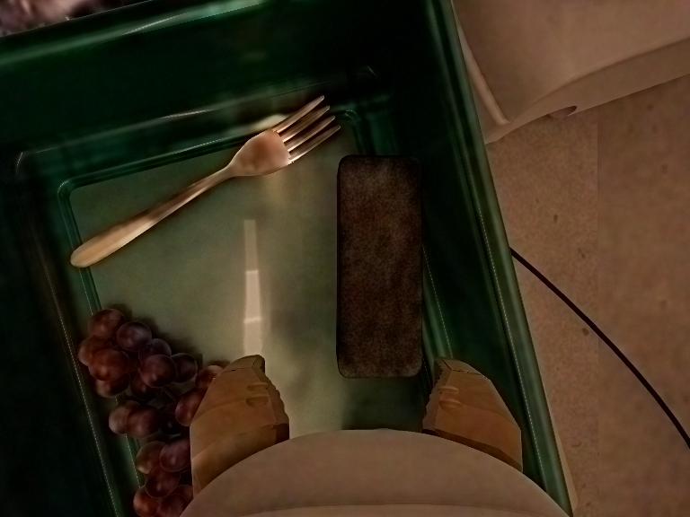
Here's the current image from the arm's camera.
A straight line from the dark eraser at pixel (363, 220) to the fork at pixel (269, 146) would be 3 inches long.
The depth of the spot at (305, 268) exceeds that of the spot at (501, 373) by 2 inches.
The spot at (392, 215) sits 8 inches from the camera.
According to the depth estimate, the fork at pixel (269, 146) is 9 inches from the camera.
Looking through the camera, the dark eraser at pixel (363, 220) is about 8 inches away.
